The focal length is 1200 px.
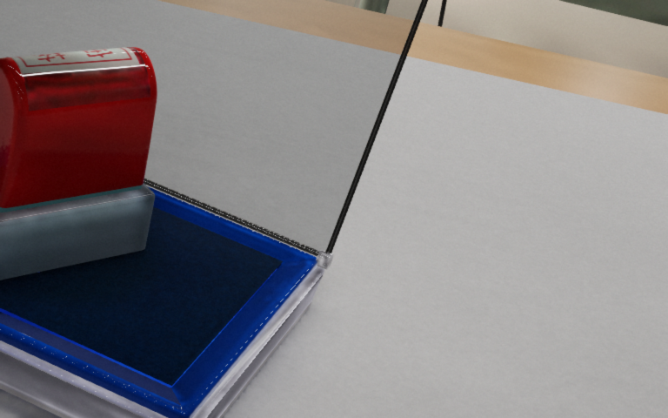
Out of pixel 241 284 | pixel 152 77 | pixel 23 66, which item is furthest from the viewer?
pixel 241 284

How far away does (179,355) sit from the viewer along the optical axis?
0.942ft

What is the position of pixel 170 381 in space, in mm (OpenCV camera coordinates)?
(-38, 40, 278)

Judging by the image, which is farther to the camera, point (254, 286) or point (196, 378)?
point (254, 286)

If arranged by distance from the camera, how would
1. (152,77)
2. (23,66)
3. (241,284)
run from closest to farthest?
(23,66) < (152,77) < (241,284)

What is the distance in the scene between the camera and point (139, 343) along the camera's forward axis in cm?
28.7

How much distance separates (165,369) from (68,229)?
1.82 inches

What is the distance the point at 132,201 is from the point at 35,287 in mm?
33

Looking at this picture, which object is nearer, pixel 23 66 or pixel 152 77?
pixel 23 66

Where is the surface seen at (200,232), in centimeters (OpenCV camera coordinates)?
(-3.7, 0.7, 33.6)

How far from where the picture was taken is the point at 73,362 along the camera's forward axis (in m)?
0.275

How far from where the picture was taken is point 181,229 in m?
0.335

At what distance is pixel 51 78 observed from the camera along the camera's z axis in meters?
0.280

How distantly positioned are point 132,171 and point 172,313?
38 millimetres

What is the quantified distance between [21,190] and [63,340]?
1.47 inches

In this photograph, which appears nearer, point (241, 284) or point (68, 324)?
point (68, 324)

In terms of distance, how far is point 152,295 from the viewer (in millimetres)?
305

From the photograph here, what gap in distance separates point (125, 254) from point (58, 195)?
3.0 cm

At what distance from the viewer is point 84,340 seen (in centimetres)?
28.3

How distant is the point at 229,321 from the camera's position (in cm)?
30.4

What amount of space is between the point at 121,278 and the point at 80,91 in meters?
0.052

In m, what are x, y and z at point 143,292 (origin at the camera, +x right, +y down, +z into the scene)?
(-0.049, 0.021, 0.306)

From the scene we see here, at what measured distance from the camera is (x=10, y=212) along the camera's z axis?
0.290 meters
